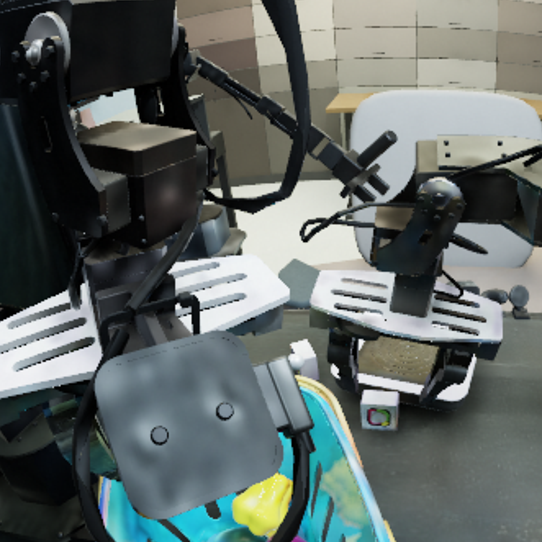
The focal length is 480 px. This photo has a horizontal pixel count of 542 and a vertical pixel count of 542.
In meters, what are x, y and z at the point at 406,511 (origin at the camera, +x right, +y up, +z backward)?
(0.120, -0.213, -0.375)

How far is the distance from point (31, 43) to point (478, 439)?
484 millimetres

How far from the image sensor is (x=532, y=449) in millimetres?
407

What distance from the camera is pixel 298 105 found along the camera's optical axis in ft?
0.49

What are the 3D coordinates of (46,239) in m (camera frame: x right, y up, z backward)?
(-0.352, 0.066, -0.707)

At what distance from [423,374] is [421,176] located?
0.966ft

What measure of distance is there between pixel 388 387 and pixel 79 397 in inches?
14.17

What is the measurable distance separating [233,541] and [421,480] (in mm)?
190

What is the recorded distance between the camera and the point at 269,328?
0.24 m

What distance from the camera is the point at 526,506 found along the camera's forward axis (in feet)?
1.15

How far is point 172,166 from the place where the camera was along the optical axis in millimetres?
158

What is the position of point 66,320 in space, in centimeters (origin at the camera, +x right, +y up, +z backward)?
(-9.2, -1.7, -20.2)

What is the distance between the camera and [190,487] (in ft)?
0.39

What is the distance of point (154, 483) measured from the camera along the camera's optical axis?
11.6 cm

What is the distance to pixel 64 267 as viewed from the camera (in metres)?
0.75

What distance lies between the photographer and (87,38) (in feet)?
0.44
